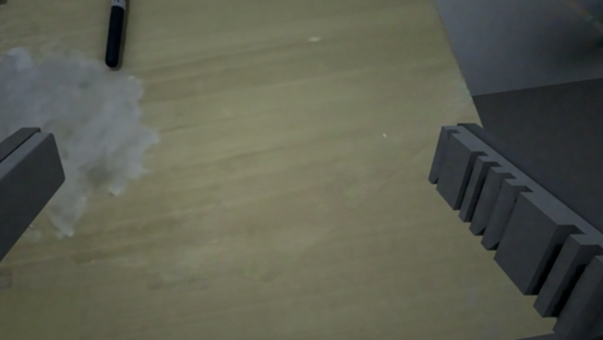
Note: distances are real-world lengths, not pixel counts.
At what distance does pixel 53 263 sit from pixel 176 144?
0.158 meters

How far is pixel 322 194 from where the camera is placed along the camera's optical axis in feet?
1.276

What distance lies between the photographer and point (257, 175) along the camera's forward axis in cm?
38.6

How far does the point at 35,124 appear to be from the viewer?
1.213 feet

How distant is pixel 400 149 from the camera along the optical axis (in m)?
0.417

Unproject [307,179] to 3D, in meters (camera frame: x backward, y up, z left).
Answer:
(-0.392, -0.010, -0.004)

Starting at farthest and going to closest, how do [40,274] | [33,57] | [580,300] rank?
[33,57], [40,274], [580,300]

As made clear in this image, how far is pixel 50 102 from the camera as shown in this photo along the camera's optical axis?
380mm

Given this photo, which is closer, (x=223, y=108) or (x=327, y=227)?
(x=327, y=227)

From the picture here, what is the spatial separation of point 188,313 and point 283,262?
95 millimetres

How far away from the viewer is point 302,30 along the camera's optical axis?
1.476ft

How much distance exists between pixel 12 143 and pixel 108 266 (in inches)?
12.20

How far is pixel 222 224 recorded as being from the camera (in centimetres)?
36.5

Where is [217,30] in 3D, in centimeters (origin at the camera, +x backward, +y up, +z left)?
(-43.6, 14.9, 9.3)

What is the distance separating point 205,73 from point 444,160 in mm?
370

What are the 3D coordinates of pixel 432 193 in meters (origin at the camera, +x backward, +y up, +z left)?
(-0.405, -0.024, -0.123)

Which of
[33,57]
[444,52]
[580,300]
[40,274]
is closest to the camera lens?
[580,300]

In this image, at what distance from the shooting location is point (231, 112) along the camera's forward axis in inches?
15.94

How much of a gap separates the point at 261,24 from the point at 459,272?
31.9cm

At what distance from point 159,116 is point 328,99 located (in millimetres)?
173

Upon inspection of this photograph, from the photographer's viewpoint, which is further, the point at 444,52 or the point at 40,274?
the point at 444,52

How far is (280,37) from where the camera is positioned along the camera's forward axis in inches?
17.46

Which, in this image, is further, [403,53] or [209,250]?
[403,53]
